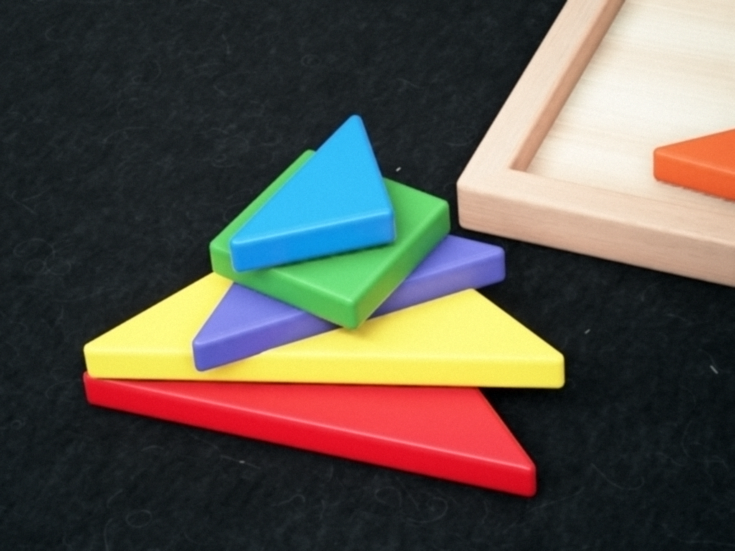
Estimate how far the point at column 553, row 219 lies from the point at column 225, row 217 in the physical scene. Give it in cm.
about 7.4 cm
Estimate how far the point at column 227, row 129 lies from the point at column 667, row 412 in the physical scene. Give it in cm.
about 13.6 cm
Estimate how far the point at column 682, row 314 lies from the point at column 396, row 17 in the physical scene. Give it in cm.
about 12.6 cm
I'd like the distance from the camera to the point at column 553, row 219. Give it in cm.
about 59.3 cm
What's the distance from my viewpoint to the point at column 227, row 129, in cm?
about 63.8 cm
